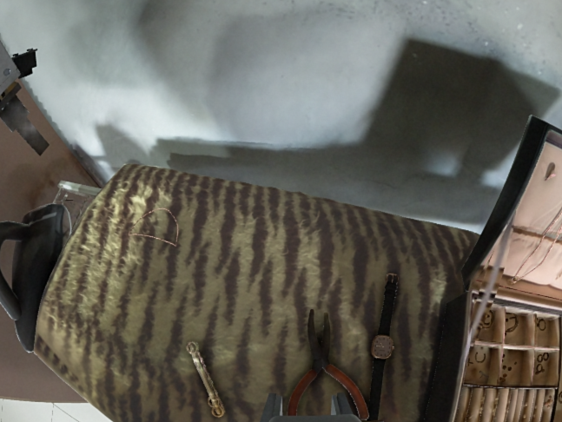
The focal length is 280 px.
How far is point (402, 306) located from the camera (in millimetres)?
248

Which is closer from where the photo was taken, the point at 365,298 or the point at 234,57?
the point at 365,298

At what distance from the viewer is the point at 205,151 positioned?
17.62 inches

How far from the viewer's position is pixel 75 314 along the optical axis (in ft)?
0.822

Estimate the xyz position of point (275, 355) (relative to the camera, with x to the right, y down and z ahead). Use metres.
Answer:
(-0.006, 0.134, 0.234)

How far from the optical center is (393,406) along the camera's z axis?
0.643ft

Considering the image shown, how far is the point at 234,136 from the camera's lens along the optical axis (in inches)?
15.97

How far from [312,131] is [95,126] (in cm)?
40.2

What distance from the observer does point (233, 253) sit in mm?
290

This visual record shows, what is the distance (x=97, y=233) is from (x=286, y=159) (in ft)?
0.966

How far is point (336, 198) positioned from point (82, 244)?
412 mm

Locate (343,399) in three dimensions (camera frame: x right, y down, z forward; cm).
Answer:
(3.1, 9.7, 11.6)

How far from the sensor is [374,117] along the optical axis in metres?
0.322

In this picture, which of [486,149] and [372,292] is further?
[486,149]

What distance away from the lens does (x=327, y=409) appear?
20.2 cm

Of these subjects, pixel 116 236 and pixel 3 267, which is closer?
pixel 116 236

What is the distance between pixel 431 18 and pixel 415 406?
374 mm
